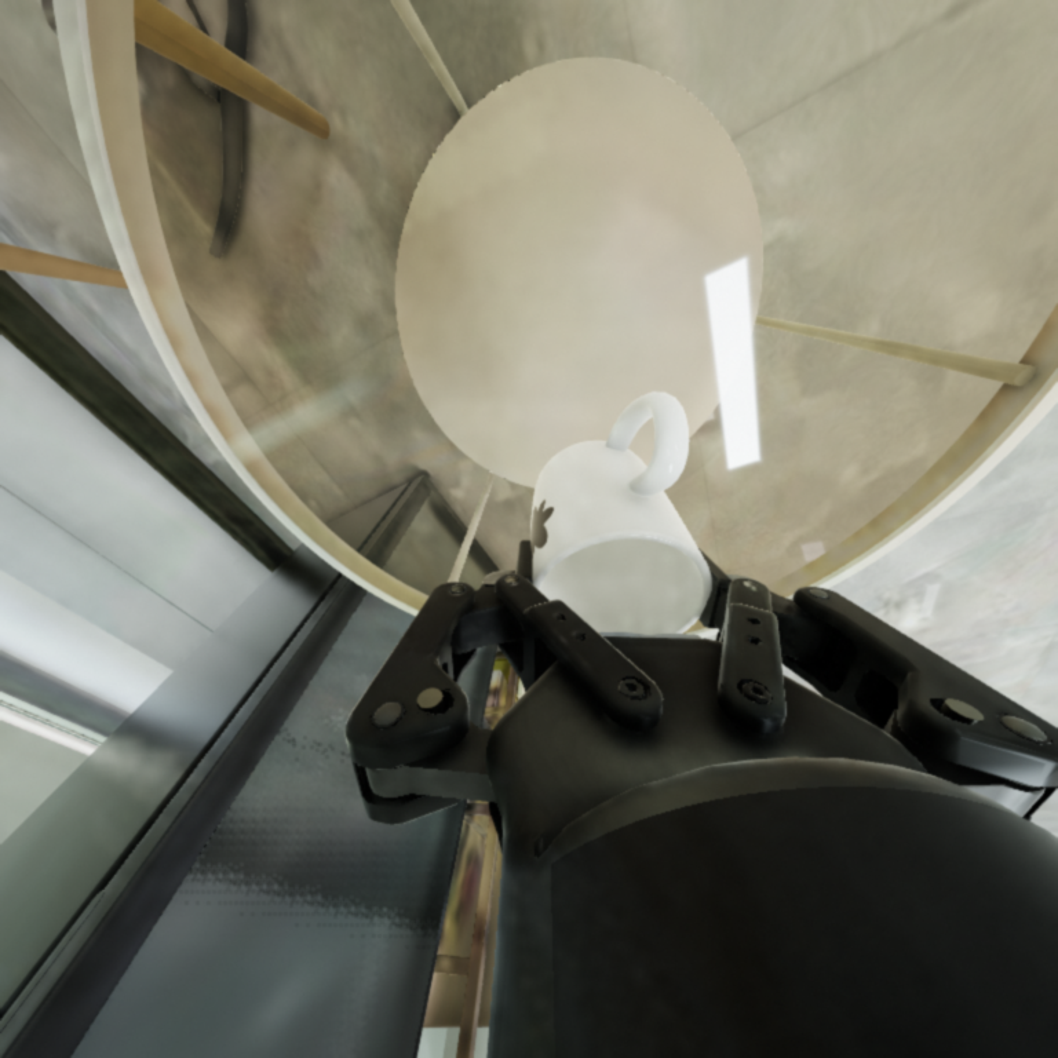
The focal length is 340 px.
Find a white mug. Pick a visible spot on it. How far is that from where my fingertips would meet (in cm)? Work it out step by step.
Where the fingertips would meet: at (604, 554), depth: about 17.1 cm
White mug: at (653, 564), depth: about 17.6 cm
Ahead = object depth - fingertip depth = 17.6 - 17.1 = 0.5 cm
Right of the fingertips: about 2.8 cm
Down from the fingertips: about 0.6 cm
Straight-line distance = sqrt(ahead^2 + right^2 + down^2) = sqrt(0.5^2 + 2.8^2 + 0.6^2) = 2.9 cm
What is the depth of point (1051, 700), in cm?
109.4
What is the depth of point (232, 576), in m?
0.82
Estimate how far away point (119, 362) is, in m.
0.70
